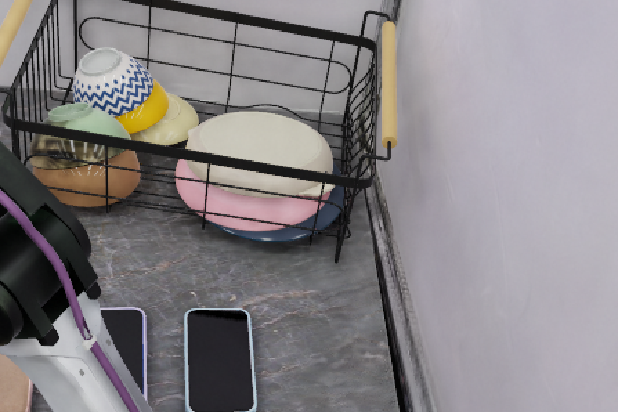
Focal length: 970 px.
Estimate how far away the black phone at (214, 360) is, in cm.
106.2
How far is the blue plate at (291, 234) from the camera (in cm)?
119.3
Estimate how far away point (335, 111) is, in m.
1.493
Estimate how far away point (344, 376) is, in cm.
112.0
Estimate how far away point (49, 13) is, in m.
1.225
